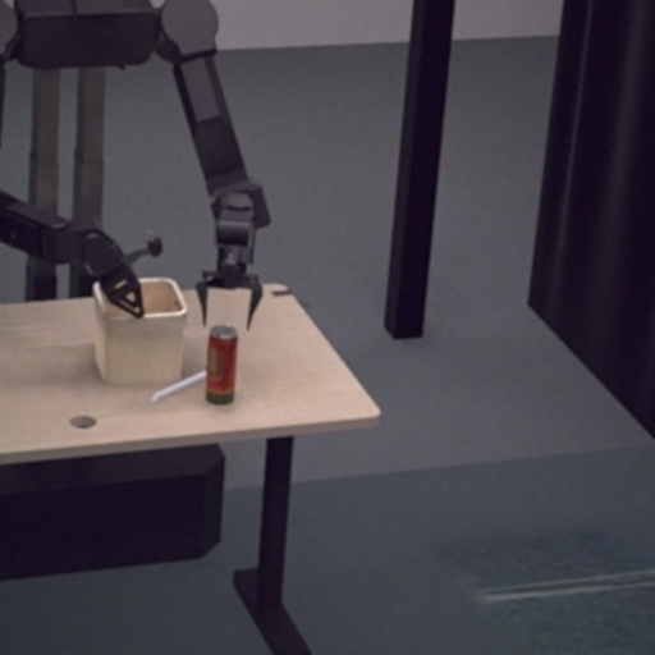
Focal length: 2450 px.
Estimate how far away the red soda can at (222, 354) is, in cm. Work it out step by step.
Physical span ≈ 15.4 cm
Opposite edges: (219, 407), (224, 324)
Span in pixels = √((224 − 219)² + (407 − 324)²) = 83 px
Depth = focal length × physical span ÷ span in pixels = 2450 × 15.4 ÷ 83 = 454.6 cm
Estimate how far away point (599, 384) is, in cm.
614.1
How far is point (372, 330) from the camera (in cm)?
633.1
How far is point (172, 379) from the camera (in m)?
4.60
